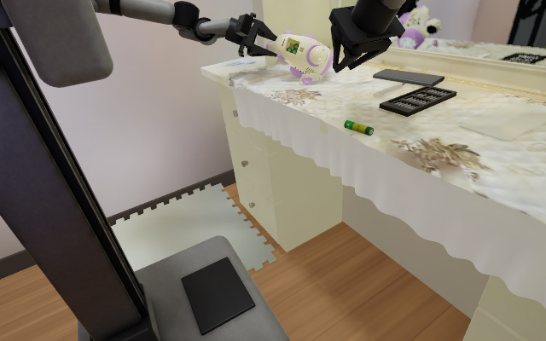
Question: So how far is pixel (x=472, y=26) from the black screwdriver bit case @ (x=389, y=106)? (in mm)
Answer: 270

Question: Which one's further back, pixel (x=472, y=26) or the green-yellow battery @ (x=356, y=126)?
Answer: pixel (x=472, y=26)

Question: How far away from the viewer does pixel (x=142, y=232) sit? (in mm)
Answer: 1330

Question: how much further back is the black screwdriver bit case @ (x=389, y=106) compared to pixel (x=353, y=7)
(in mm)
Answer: 108

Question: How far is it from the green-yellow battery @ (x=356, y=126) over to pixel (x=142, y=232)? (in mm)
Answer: 1147

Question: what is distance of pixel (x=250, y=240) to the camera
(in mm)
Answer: 1252

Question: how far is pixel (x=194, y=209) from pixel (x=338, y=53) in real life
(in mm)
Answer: 1110

